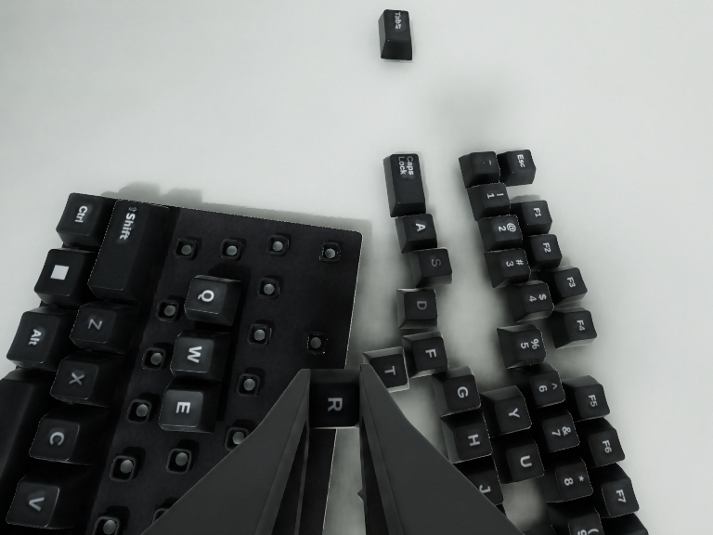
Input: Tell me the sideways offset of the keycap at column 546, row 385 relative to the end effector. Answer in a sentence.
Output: Centering the tool tip on the keycap at column 546, row 385 calls for a sideways translation of 8.9 centimeters to the right.
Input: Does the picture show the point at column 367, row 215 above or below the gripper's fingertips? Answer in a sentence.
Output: The point at column 367, row 215 appears above the gripper's fingertips in the picture.
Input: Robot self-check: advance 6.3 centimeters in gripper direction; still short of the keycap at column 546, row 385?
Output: no
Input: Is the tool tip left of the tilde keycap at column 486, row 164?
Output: yes
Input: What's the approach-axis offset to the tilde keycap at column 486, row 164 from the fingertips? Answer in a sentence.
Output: The approach depth from the fingertips to the tilde keycap at column 486, row 164 is about 9.5 centimeters.
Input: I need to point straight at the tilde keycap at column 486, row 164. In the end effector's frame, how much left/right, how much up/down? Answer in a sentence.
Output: To center the tilde keycap at column 486, row 164 on the tool axis, the gripper moves 7.5 centimeters to the right and 5.0 centimeters up.
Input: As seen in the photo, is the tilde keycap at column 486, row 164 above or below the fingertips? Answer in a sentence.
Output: In the photo, the tilde keycap at column 486, row 164 is above the fingertips.
